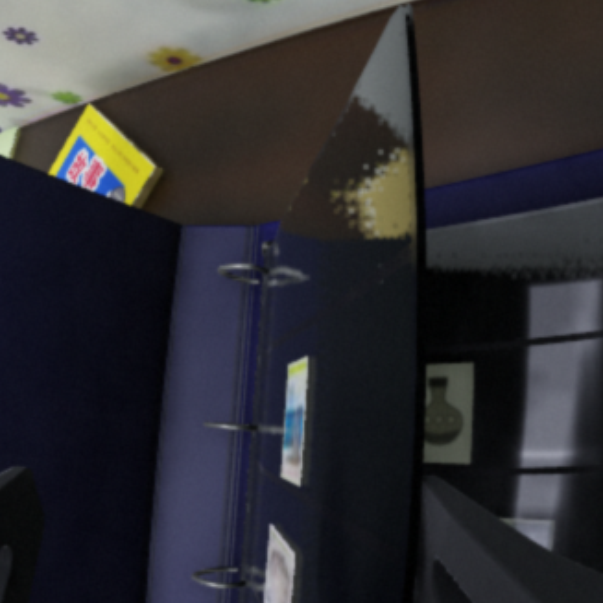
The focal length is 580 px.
3D distance between point (327, 200) and point (487, 98) ... 149 mm.
point (548, 152) vs point (327, 200) nearer ... Point (327, 200).
point (487, 98) depth (from camera) ... 272 mm.
point (456, 441) z-depth ... 240 mm.
